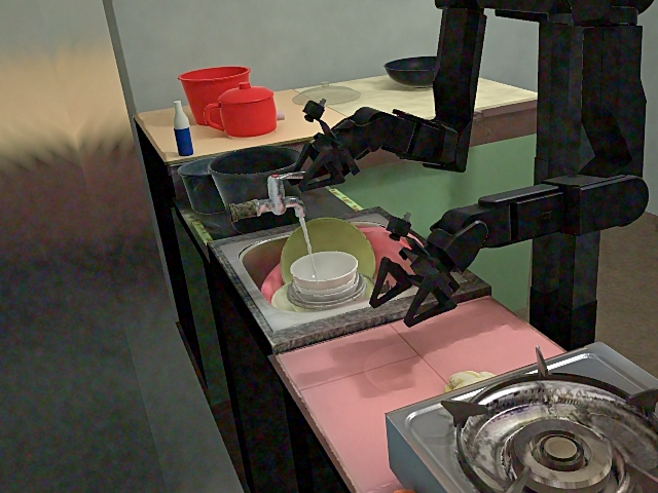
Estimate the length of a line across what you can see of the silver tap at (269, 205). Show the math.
Real span ~ 13.7 cm
Edges: (226, 208), (303, 203)
Span in pixels = sqrt((303 - 226)**2 + (208 - 203)**2) = 77 px
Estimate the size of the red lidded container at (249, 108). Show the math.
Real span ~ 20.0 cm
Edges: (215, 129), (273, 98)
Span in pixels = sqrt((273 - 215)**2 + (129 - 98)**2) = 66 px
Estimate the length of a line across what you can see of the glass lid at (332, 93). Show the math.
Real span ~ 21.6 cm
Edges: (300, 93), (359, 93)
Span in pixels = 359 - 300 = 59 px
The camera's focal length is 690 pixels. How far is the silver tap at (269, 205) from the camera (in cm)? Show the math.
Depth = focal length * real span / span in pixels = 690 * 13.7 / 77 = 122.8 cm
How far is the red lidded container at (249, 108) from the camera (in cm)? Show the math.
Depth = focal length * real span / span in pixels = 690 * 20.0 / 66 = 209.1 cm
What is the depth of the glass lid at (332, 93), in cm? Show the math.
Depth = focal length * real span / span in pixels = 690 * 21.6 / 59 = 252.6 cm
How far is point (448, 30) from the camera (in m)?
1.45
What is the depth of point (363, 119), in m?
1.22
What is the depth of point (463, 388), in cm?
84.6
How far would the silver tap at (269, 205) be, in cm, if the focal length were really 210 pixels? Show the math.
Depth = focal length * real span / span in pixels = 210 * 13.7 / 77 = 37.4 cm
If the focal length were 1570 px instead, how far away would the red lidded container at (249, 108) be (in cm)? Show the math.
Depth = focal length * real span / span in pixels = 1570 * 20.0 / 66 = 475.8 cm
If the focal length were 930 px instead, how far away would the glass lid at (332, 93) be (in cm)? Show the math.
Depth = focal length * real span / span in pixels = 930 * 21.6 / 59 = 340.5 cm
